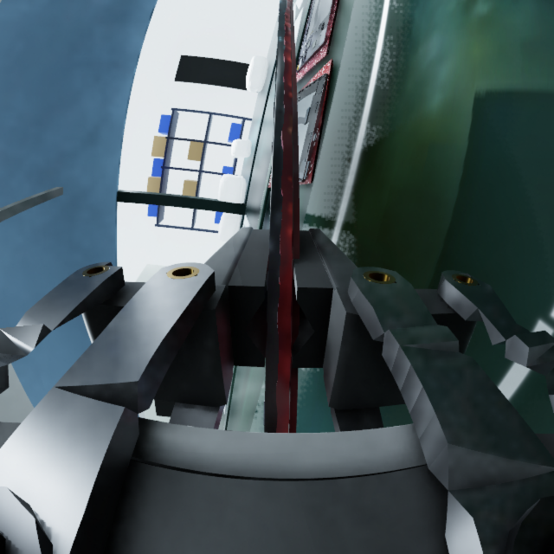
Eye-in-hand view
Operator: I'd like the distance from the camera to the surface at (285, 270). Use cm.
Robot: 6.6 centimeters.
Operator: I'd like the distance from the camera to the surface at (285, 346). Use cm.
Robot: 6.2 centimeters.
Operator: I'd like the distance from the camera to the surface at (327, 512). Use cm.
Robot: 1.5 centimeters.
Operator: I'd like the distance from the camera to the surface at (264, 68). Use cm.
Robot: 90.6 centimeters.
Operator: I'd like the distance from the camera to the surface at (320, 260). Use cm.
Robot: 7.1 centimeters.
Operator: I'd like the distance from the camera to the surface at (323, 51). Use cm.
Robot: 32.9 centimeters.
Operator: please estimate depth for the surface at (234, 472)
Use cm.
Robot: 1.9 centimeters.
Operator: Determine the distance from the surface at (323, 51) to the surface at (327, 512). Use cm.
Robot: 50.0 centimeters.
